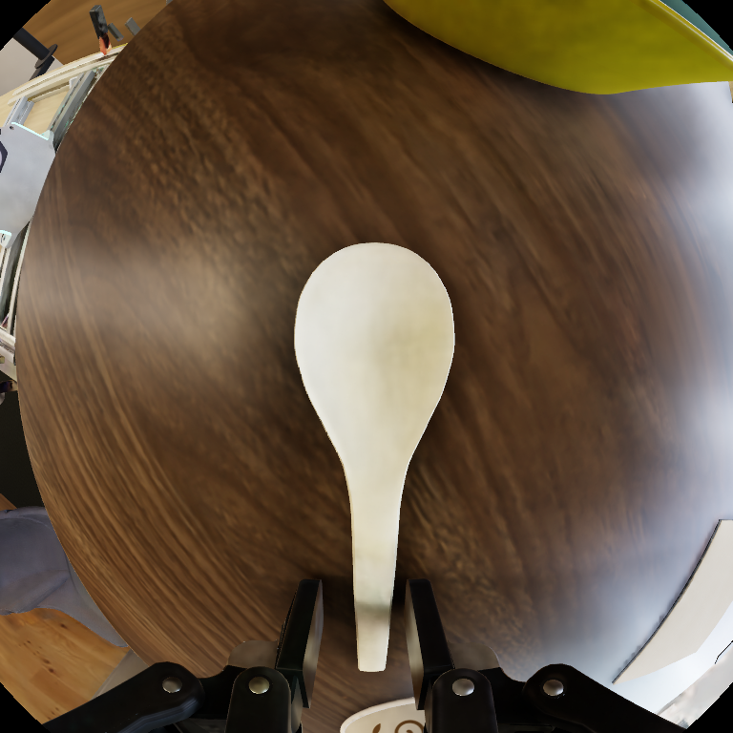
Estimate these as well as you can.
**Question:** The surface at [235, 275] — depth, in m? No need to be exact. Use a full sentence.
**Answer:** The distance between the camera and the surface at [235, 275] comes out to 0.08 m.

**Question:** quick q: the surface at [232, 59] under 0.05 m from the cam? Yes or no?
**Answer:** no

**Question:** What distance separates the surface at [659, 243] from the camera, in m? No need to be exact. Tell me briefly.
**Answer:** The surface at [659, 243] sits 0.08 m from the camera.

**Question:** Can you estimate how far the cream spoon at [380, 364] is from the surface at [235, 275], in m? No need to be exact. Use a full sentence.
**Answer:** The surface at [235, 275] and the cream spoon at [380, 364] sit about 0.05 m from each other.

